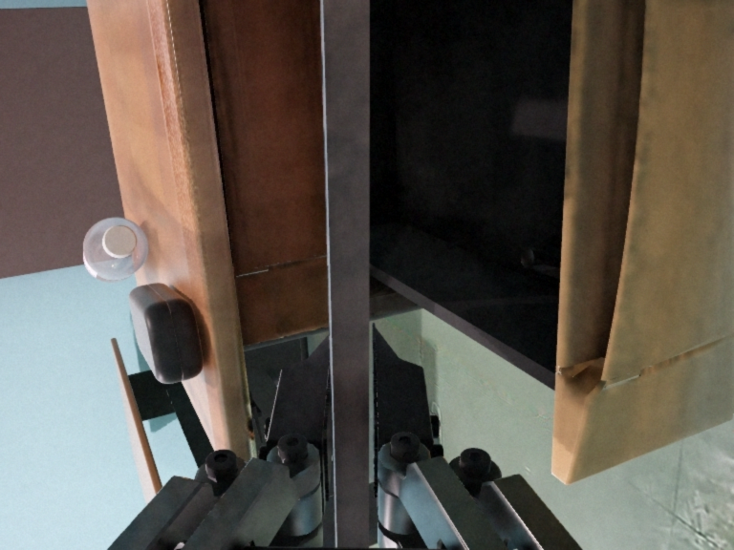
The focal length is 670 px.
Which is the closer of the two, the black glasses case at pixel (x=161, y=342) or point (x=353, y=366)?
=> I'd say point (x=353, y=366).
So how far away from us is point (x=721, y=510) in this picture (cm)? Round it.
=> Depth: 100 centimetres.
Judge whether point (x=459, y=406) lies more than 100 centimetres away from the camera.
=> Yes
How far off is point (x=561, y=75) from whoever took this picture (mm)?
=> Around 460 millimetres.
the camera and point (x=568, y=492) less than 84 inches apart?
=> Yes
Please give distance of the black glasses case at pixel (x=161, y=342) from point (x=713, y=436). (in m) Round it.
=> About 0.85 metres apart.
